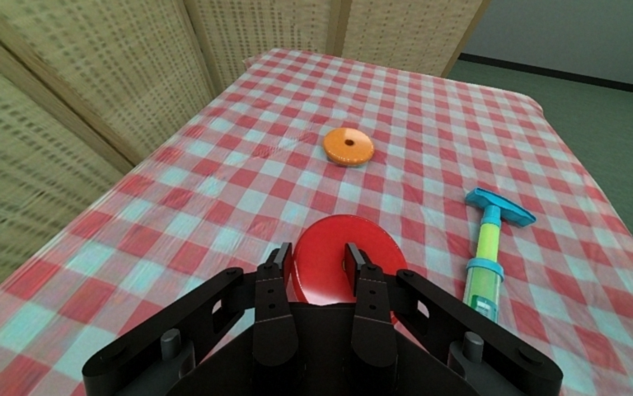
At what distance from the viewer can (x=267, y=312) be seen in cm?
6.5

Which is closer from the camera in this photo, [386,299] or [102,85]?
[386,299]

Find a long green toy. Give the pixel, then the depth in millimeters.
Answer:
[480,277], 193 millimeters

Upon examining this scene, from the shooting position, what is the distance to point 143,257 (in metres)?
0.205

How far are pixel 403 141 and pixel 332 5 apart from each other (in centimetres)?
56.8

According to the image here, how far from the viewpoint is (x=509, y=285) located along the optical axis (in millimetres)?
218

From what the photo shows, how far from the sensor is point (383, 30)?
0.666 meters

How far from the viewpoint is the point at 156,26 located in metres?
0.533

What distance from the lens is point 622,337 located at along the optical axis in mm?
193

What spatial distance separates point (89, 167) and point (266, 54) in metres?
0.510

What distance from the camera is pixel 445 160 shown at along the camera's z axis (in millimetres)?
332

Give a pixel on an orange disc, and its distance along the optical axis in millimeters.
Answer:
(358,149), 307 millimeters

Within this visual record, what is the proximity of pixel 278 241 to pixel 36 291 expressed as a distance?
0.754 feet

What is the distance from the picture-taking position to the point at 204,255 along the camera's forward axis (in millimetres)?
212

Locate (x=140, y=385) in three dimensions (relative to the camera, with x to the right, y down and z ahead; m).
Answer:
(-0.050, 0.053, 0.054)

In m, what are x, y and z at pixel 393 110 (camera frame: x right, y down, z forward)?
(0.168, -0.192, 0.410)

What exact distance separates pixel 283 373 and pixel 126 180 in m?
0.339

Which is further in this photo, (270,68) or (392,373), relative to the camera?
(270,68)

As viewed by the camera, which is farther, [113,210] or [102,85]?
[102,85]
